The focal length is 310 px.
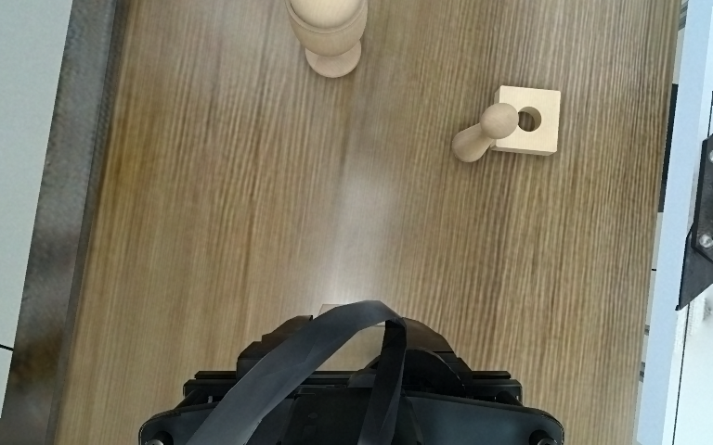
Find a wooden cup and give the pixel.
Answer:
[338, 50]

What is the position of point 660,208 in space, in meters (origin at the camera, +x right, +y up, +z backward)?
(0.641, 0.030, -0.646)

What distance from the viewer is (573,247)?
0.225 metres

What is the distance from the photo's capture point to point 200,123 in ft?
0.757

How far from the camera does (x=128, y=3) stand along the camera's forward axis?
9.30 inches

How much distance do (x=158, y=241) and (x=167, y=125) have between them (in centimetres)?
8.7

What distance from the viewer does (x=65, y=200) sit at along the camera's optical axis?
229 millimetres

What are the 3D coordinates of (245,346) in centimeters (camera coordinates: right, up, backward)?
(-8.1, -9.1, -22.4)

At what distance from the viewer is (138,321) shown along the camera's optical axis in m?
0.226

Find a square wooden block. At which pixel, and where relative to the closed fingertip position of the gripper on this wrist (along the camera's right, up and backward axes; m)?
[528,100], offset (0.125, 0.142, -0.081)

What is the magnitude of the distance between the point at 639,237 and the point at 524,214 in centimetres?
8.5

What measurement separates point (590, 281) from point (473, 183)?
0.366 feet

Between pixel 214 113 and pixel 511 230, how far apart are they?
23.8 centimetres

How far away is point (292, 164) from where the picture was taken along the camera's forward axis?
0.229m

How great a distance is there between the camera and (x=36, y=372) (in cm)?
22.4

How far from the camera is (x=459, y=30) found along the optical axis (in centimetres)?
23.2
